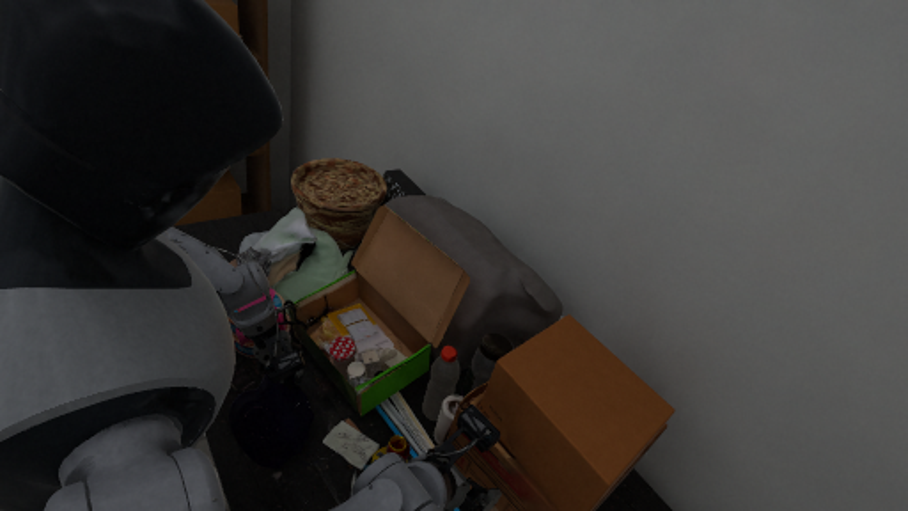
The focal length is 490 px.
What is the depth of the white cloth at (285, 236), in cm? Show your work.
Actual span ≈ 14.1 cm
Edges: (262, 252), (306, 223)
Span in the image = √((306 - 262)² + (252 - 223)²) = 53 px
Depth = focal length · actual span / span in the image = 490 · 14.1 / 53 = 130.4 cm
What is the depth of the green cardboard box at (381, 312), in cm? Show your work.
Actual span ≈ 38.4 cm
Edges: (328, 374), (439, 248)
Span in the image = √((439 - 328)² + (374 - 248)²) = 168 px
Depth = focal length · actual span / span in the image = 490 · 38.4 / 168 = 112.0 cm
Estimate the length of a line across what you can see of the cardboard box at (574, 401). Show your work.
Actual span ≈ 26.5 cm
Edges: (520, 463), (615, 356)
Span in the image = √((615 - 520)² + (463 - 356)²) = 143 px
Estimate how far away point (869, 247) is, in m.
0.726
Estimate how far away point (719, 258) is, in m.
0.910
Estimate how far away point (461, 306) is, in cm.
113.6
